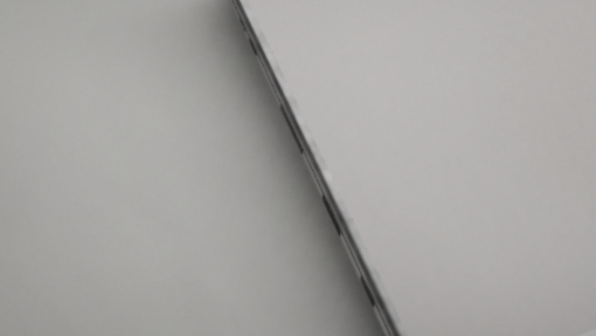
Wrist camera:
How much farther point x=127, y=56 is than point x=403, y=303 from the camera: 2 in.
Relative to the camera, point x=526, y=28 sits at a depth of 10 in.
The straight-line distance between point x=46, y=220 and point x=403, y=303 is 3 in.
The 3D distance between point x=210, y=146 and point x=526, y=28 comes to 3 in.
